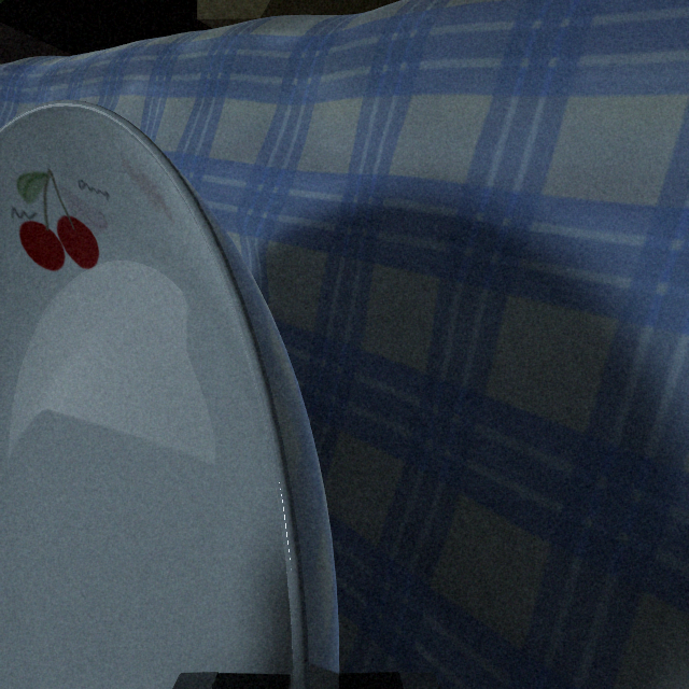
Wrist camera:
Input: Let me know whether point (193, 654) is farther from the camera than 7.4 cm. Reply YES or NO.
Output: YES.
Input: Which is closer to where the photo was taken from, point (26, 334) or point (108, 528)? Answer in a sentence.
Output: Checking point (26, 334) against point (108, 528), the one with less depth is point (108, 528).
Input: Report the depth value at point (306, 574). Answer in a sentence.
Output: From where the picture was taken, point (306, 574) is about 6 cm away.
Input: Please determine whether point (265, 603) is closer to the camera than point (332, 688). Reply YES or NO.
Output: NO.
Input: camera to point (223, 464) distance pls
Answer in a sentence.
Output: Point (223, 464) lies at roughly 11 cm from the camera.
